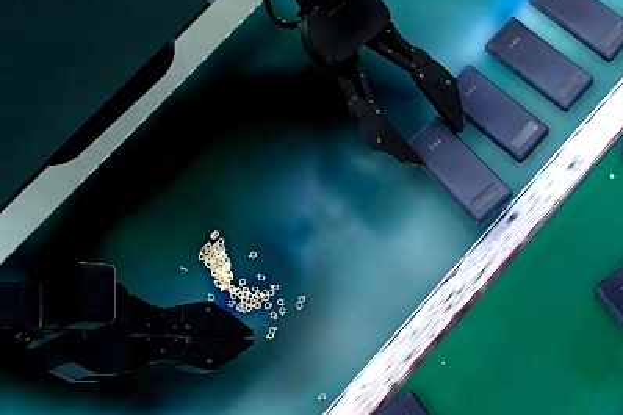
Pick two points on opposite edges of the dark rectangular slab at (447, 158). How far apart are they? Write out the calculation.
Real span: about 11.3 cm
Endpoints: (420, 130), (496, 209)
Span in the image = sqrt((496 - 420)^2 + (209 - 130)^2) = 110 px
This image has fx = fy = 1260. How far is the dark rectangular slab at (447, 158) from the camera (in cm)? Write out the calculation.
Distance from the camera = focal length * real span / span in the image = 1260 * 11.3 / 110 = 129.4 cm
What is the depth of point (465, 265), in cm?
127.6
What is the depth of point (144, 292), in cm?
127.7
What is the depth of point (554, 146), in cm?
131.6
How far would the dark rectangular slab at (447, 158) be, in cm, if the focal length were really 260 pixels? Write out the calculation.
Distance from the camera = focal length * real span / span in the image = 260 * 11.3 / 110 = 26.7 cm
